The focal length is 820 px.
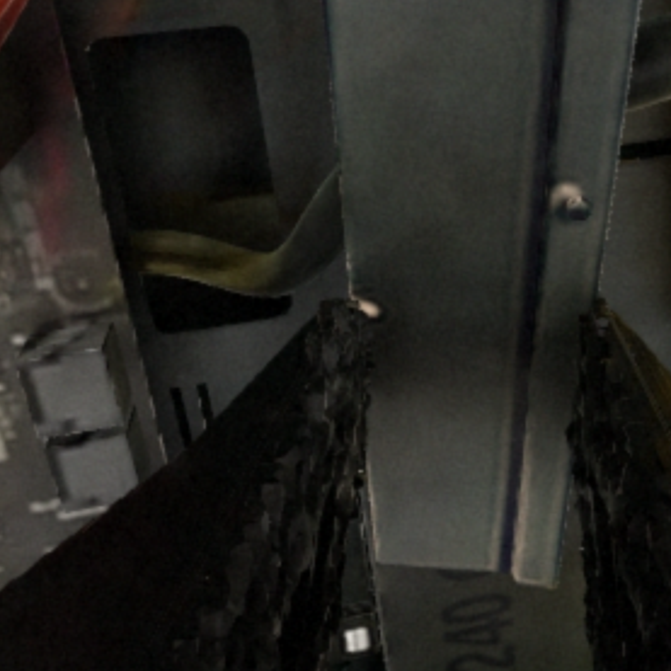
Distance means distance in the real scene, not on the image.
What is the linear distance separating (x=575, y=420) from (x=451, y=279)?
2.3cm

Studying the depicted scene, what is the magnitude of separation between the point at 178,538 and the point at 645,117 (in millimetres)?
116

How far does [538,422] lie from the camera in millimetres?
106

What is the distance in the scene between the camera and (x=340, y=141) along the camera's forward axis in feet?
0.271

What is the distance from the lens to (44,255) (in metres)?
0.141

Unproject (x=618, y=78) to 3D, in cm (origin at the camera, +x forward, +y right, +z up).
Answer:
(6.9, 2.6, 2.3)

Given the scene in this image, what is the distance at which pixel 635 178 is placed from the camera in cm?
14.5

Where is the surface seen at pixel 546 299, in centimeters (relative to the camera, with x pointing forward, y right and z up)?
(9.0, 2.4, 0.4)

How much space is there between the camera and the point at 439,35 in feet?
0.235

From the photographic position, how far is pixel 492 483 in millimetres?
119

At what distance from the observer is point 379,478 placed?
0.123 meters

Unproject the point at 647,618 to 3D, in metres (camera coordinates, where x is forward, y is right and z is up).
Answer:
(0.065, 0.024, -0.021)

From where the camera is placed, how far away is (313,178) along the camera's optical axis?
0.142 m

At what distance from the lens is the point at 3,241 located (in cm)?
13.9
